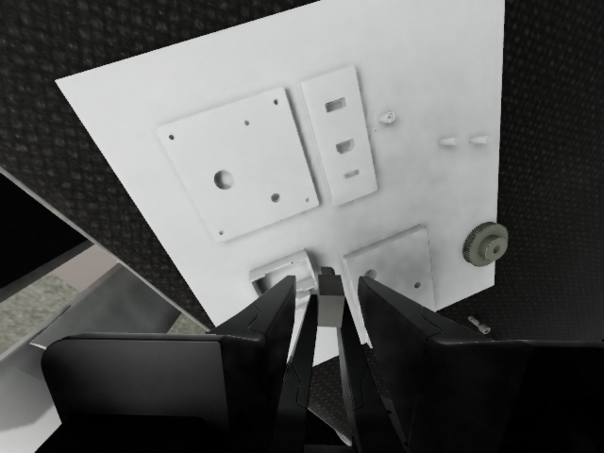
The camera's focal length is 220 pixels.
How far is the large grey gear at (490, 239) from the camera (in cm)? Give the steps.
Real size: about 6.5 cm
Endpoints: (465, 259), (506, 228)
Apparent size = sqrt((506 - 465)^2 + (259 - 228)^2) = 51 px
Distance = focal length * real size / apparent size = 220 * 6.5 / 51 = 28.0 cm
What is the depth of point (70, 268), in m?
0.73
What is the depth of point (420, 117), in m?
0.23
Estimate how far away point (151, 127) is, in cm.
18.0
